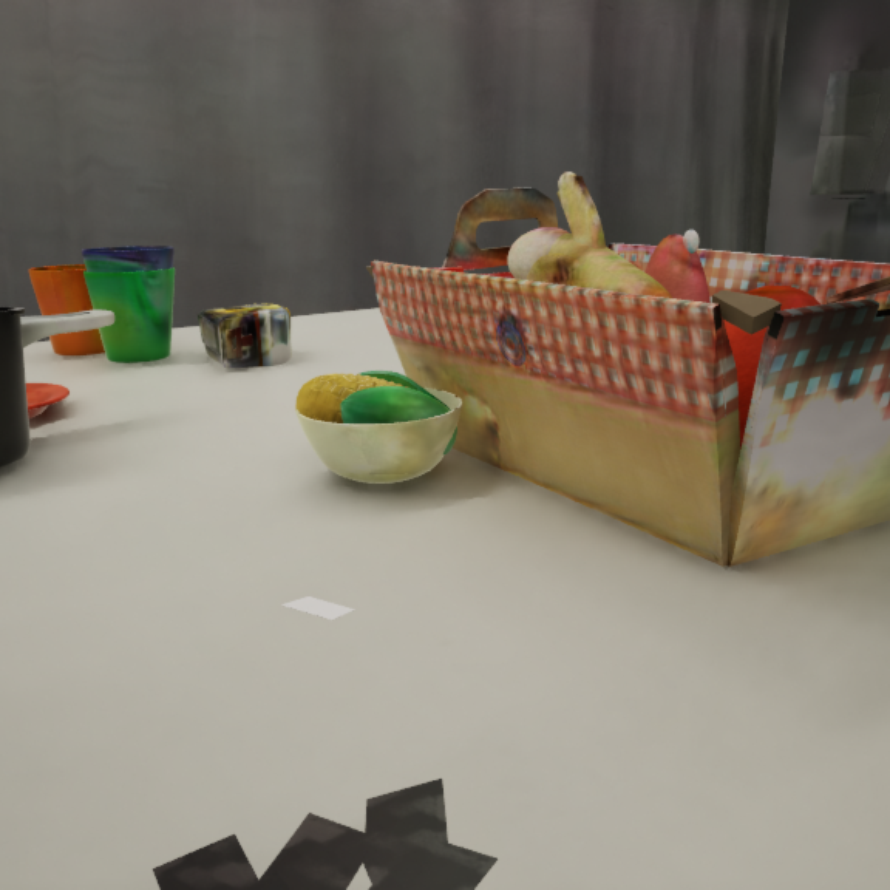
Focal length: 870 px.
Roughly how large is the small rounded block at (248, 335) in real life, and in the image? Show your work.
Physical size ≈ 8.1 cm
Opposite edges: (202, 338), (290, 334)
Apparent size = √((290 - 202)² + (338 - 334)²) = 88 px
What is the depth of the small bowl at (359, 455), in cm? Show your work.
Physical size ≈ 6.9 cm
Opposite edges: (313, 450), (455, 428)
Apparent size = √((455 - 313)² + (450 - 428)²) = 144 px
Distance = focal length · physical size / apparent size = 870 · 6.9 / 144 = 41.7 cm
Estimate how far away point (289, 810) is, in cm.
20.0
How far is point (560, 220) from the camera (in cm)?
167.8
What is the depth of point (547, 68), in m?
1.577
